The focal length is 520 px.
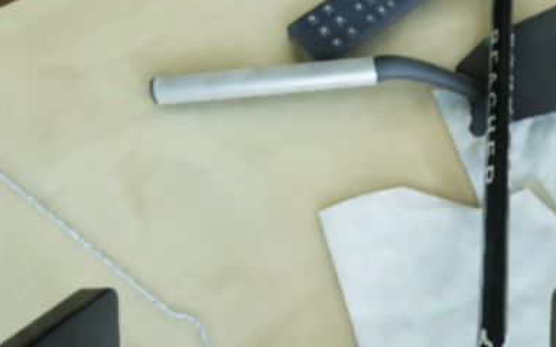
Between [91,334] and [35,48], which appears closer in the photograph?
[91,334]

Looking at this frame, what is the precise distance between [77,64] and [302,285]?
23.6cm

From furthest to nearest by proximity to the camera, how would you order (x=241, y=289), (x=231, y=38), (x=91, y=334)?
(x=231, y=38)
(x=241, y=289)
(x=91, y=334)

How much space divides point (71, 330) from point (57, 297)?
0.279 meters

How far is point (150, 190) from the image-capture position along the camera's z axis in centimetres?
36.6

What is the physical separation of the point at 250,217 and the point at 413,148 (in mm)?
126

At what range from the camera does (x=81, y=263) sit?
0.351 m

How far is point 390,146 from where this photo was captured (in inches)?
14.50

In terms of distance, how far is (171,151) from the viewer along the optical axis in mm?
375

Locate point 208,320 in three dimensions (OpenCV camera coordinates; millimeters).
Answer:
(-42, 90, 334)

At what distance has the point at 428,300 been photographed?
328mm

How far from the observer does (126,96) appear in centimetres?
39.2

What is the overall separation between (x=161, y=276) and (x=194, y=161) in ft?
0.263

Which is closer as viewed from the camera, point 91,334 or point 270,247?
point 91,334

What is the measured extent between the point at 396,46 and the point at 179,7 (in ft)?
0.578

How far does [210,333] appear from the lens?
13.06 inches

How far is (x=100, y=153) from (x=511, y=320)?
0.297 meters

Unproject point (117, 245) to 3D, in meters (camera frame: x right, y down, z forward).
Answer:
(-0.103, 0.046, 0.354)

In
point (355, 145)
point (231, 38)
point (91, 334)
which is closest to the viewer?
point (91, 334)

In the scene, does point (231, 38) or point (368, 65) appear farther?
point (231, 38)

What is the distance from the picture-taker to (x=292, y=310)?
0.333 meters

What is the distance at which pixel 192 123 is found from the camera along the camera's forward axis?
1.253 feet

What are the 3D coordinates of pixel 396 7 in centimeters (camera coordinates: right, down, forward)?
(9.1, -12.7, 38.3)
